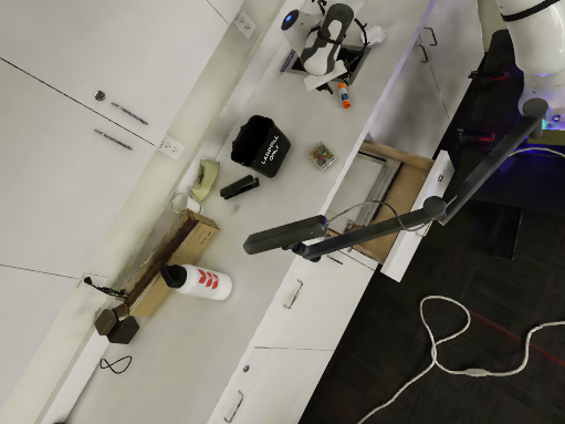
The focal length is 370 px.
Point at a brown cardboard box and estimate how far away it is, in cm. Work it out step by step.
Position in the image: (188, 230)
Endpoints: (123, 319), (205, 217)
Size in the image = √((205 - 123)² + (319 - 217)²) = 131 px
Physical size ≈ 49.0 cm
Distance from the camera = focal length × physical size / size in the image = 370 × 49.0 / 131 = 138.4 cm
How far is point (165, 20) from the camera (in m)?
0.98
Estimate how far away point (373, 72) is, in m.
1.35
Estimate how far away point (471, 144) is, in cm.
113.7
